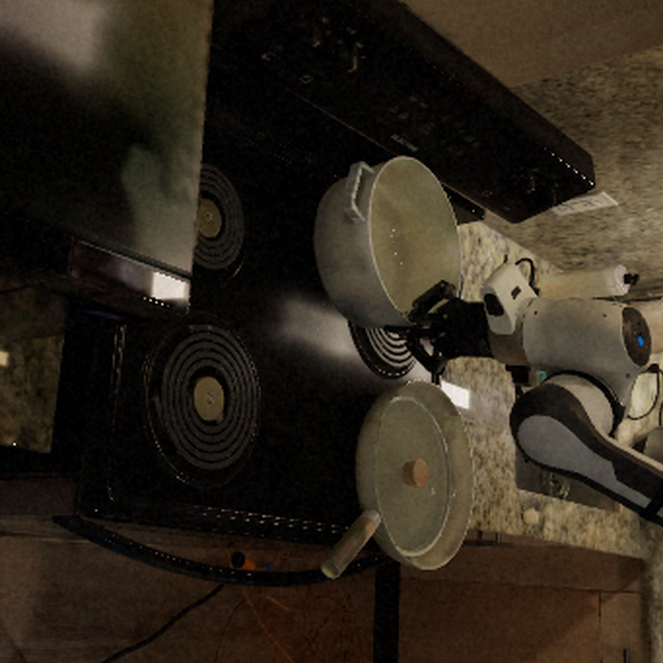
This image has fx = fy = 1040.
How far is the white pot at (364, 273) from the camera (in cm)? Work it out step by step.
Actual size ≈ 22.4 cm
Opposite edges: (375, 165), (398, 326)
Size in pixels = √((398 − 375)² + (326 − 165)²) = 163 px
Distance from the camera = focal length × actual size / size in pixels = 1040 × 22.4 / 163 = 142.9 cm
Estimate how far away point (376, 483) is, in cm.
149.5
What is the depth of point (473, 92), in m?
1.400
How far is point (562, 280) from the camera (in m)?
2.213
